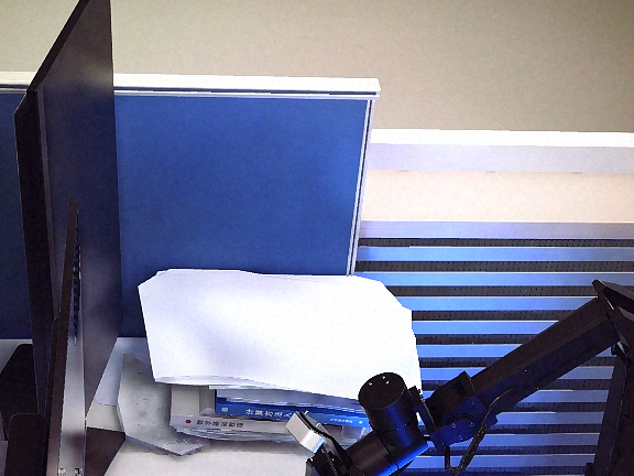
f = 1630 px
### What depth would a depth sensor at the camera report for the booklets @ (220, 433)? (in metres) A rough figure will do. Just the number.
2.3

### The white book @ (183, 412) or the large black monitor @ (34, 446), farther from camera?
white book

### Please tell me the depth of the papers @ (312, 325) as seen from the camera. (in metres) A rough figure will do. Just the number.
2.4

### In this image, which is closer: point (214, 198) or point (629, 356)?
point (629, 356)

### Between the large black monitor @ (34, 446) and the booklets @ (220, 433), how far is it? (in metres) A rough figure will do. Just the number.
0.6

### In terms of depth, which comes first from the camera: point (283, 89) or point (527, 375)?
point (527, 375)

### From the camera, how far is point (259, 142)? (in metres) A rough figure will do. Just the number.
2.4

